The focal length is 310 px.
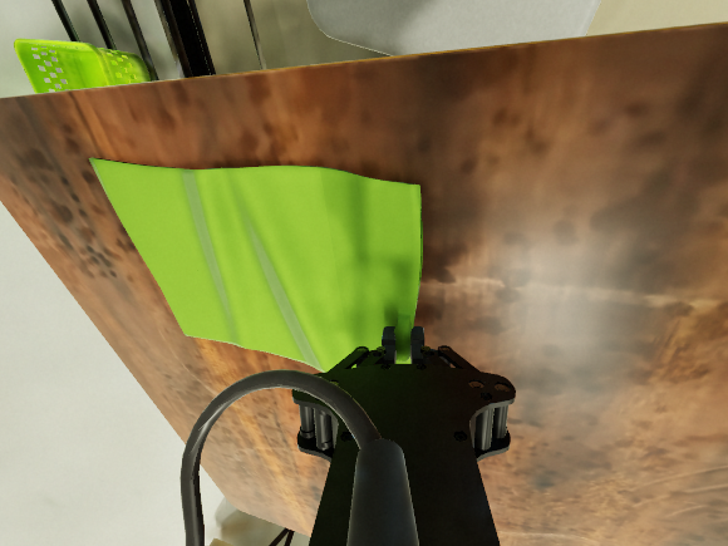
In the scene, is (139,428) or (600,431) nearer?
(600,431)

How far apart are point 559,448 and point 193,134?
1.139 ft

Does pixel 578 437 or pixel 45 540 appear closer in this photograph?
pixel 578 437

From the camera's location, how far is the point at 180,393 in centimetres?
43.9

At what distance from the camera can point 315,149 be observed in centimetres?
18.0

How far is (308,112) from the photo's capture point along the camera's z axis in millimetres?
171

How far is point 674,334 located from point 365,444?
202 millimetres

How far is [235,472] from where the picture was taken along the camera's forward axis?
534 millimetres

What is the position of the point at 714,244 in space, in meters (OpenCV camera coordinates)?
(0.164, -0.014, 0.120)

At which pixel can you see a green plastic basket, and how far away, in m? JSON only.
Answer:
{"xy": [80, 59], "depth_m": 0.644}

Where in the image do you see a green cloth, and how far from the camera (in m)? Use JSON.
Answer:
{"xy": [285, 229], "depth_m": 0.213}

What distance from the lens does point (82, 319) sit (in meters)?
0.774

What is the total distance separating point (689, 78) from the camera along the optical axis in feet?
0.330

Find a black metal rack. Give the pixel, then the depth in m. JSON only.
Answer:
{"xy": [171, 25], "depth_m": 0.556}

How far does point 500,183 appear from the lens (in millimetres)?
147

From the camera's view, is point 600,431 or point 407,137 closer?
point 407,137

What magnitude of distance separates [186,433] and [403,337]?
1.620 feet

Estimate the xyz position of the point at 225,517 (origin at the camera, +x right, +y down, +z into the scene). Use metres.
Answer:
(-0.479, 0.892, 1.185)

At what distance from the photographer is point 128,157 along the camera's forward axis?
0.244m

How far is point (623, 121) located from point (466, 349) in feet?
0.512
